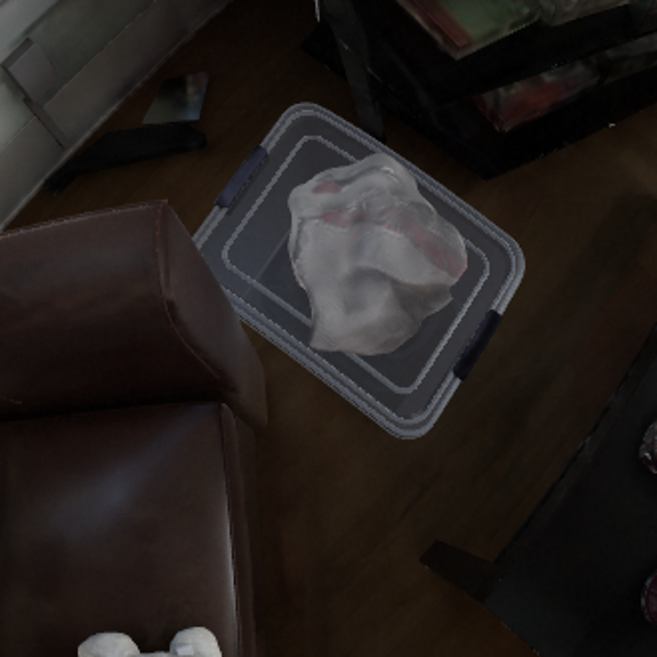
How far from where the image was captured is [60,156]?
1253 millimetres

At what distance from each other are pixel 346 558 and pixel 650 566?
563mm

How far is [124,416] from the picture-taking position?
2.199ft

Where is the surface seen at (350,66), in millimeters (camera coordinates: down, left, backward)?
(-473, -54, -1089)

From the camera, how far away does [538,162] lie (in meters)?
1.252

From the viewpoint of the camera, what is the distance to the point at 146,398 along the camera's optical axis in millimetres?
701

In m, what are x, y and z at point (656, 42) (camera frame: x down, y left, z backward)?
(-0.606, -0.736, -1.164)

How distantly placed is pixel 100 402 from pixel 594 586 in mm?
596

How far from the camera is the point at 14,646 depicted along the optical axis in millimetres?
553

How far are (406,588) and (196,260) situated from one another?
0.733 meters

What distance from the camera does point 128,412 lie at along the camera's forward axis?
2.210 feet

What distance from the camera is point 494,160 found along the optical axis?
116.8 cm

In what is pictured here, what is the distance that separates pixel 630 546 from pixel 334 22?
2.886ft

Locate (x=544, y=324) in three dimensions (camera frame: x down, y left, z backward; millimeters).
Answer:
(-10, -413, -1162)

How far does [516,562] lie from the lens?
24.44 inches

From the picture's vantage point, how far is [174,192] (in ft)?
4.073

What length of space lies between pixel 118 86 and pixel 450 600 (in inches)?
48.66
